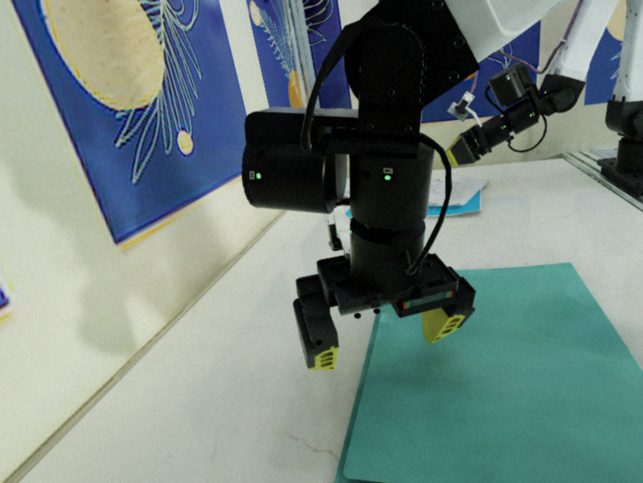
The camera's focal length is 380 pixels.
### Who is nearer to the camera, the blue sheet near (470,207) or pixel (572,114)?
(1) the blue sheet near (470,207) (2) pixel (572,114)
1

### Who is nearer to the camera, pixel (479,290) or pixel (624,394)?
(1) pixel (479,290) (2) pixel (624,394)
2

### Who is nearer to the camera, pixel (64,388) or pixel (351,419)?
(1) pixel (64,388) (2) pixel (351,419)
2

